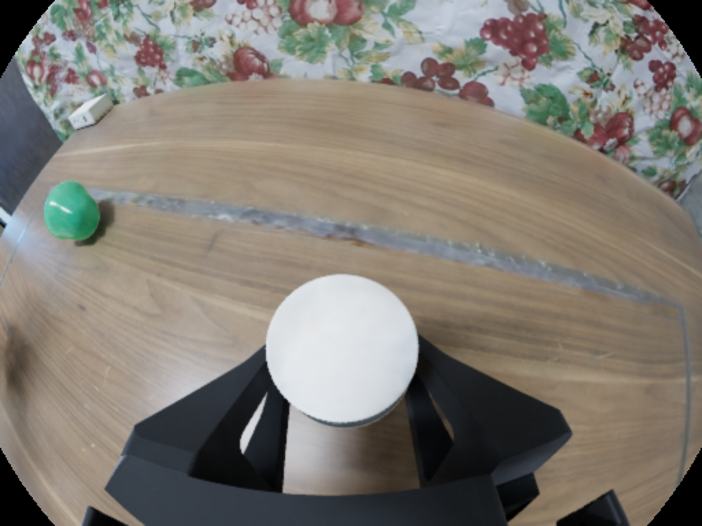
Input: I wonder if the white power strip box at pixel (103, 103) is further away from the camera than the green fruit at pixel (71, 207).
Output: yep
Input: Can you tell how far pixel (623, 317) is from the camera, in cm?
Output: 16.2 centimetres
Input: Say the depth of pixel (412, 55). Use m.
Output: 0.283 metres
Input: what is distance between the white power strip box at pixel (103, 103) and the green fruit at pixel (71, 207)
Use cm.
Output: 47.0 centimetres
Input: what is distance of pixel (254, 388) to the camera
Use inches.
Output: 2.5 inches
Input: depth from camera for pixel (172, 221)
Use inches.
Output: 8.6 inches
